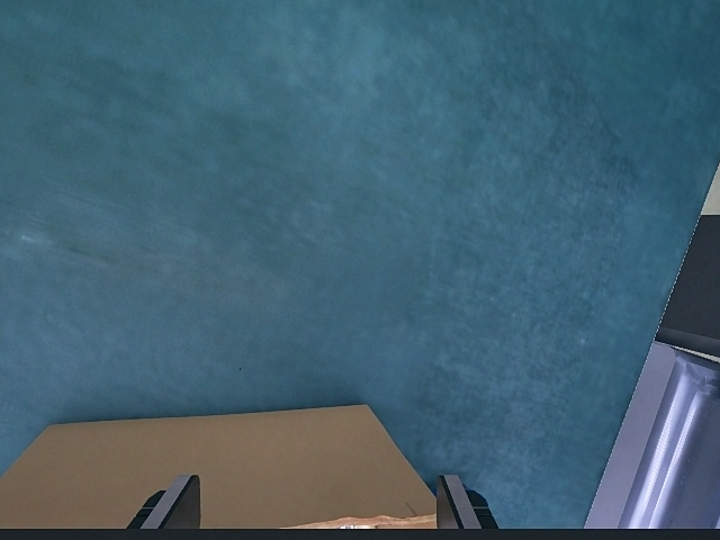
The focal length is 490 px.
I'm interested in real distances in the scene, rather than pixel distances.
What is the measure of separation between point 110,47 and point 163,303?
175 mm

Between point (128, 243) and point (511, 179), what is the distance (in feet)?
0.992

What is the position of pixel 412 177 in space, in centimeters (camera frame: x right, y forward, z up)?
(4.1, 38.6, 7.3)

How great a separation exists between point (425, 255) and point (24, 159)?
0.954 feet

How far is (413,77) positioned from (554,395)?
300 mm

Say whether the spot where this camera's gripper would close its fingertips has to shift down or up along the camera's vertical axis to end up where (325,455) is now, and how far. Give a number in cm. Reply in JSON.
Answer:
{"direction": "down", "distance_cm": 3.1}

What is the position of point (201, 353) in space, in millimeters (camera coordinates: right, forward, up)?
(-116, 352, -61)

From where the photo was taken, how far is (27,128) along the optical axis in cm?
31.1

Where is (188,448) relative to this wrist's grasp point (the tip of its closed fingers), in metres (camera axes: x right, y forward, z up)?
(-0.093, 0.123, -0.030)

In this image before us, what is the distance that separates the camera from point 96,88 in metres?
0.320

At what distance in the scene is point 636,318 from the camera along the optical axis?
1.499 feet

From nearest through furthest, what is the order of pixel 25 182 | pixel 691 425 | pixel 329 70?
pixel 25 182 → pixel 329 70 → pixel 691 425

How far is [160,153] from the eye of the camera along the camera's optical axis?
0.334 meters

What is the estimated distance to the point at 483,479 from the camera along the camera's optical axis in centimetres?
42.6

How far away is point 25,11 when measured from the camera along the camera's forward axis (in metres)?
0.305

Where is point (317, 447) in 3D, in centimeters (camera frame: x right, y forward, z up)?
(-2.7, 30.6, -11.2)

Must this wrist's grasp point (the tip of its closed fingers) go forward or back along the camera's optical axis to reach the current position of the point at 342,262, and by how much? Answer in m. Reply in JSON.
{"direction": "forward", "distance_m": 0.196}

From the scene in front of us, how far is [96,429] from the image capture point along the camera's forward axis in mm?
320

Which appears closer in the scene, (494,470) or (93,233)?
(93,233)

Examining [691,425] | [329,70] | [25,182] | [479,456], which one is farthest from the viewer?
[691,425]

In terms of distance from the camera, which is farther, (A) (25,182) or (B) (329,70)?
(B) (329,70)

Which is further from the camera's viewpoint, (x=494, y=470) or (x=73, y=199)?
(x=494, y=470)

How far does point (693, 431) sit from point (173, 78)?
2.018 ft

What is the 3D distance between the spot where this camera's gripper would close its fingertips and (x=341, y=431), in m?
0.157

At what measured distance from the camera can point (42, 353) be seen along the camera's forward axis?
32.4 centimetres

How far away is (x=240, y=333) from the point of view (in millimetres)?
359

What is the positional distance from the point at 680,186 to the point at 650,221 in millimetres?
45
